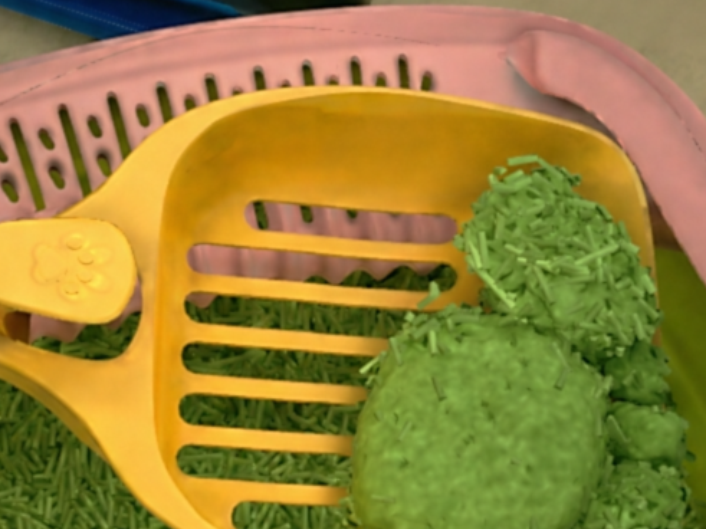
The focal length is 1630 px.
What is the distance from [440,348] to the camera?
32.3 cm

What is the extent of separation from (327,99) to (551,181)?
0.049m

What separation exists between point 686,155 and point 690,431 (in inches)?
3.82

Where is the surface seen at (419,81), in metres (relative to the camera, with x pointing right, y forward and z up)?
(0.018, 0.449, 0.050)

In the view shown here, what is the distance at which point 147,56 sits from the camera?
439mm

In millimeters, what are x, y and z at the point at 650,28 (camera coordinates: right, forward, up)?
(105, 580, 83)

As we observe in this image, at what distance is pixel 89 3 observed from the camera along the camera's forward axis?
550mm

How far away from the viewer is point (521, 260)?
0.326m

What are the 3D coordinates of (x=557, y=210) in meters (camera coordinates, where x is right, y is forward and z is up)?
(0.041, 0.329, 0.011)

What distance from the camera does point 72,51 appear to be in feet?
1.480

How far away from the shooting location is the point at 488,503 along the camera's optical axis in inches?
12.17

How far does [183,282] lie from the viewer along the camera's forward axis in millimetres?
341

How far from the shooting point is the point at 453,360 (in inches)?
12.68

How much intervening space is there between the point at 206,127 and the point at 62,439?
18.1 cm

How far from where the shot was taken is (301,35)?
44.7 cm

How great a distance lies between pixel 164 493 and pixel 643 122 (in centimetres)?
19.5
